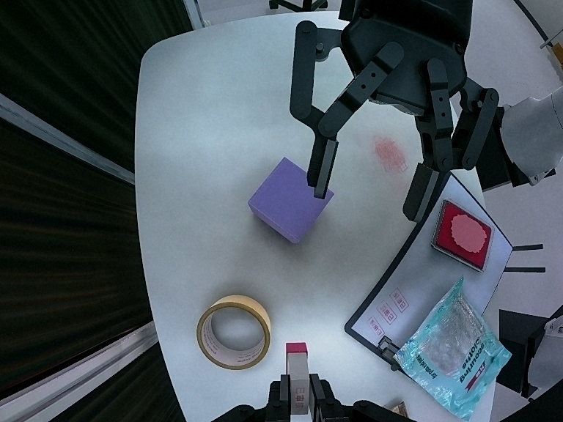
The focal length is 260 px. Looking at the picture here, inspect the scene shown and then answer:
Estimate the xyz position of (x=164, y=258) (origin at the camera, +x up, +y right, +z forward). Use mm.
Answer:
(-65, -162, 324)

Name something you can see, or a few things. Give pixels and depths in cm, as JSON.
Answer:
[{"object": "clipboard", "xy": [361, 339], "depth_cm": 31.1}, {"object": "teal cleaning cloth package", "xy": [451, 353], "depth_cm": 28.2}, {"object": "purple cube", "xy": [294, 208], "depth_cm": 27.3}, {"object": "yellow tape roll", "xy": [243, 360], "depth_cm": 27.2}]

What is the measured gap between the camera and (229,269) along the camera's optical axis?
1.067 ft

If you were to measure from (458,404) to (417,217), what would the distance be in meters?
0.433

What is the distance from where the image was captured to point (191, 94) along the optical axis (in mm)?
365

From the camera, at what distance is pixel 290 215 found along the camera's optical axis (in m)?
0.272

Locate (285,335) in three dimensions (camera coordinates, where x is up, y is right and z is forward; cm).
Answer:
(-16.6, 0.5, 31.4)

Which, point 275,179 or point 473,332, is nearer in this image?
point 275,179

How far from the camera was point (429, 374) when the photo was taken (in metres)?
0.282

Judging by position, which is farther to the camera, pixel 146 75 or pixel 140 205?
pixel 146 75

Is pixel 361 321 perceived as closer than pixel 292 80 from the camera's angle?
No

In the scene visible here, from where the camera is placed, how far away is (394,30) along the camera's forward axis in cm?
11.0

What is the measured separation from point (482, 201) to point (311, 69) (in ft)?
1.357

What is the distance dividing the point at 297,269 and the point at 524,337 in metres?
0.571

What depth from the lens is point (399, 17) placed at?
0.103 m

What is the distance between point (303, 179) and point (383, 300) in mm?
201

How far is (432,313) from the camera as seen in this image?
0.295 m

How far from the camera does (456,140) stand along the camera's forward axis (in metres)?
0.145
